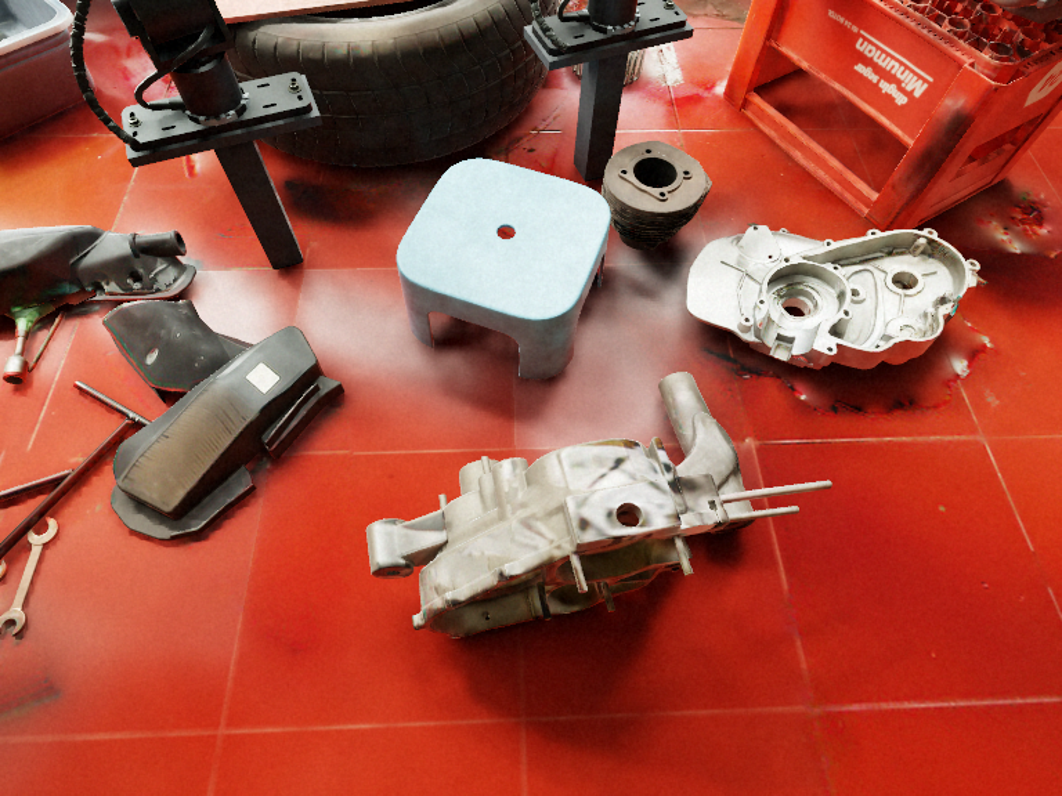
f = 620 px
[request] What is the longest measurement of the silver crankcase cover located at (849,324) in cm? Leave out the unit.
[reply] 34.6
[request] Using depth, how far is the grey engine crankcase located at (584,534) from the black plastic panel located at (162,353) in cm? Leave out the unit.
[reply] 59.8
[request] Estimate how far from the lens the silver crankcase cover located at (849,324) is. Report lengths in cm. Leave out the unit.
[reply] 81.8
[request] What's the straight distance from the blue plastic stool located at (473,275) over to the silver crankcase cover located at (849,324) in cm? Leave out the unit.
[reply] 50.1
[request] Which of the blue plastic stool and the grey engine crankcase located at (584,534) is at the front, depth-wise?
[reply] grey engine crankcase
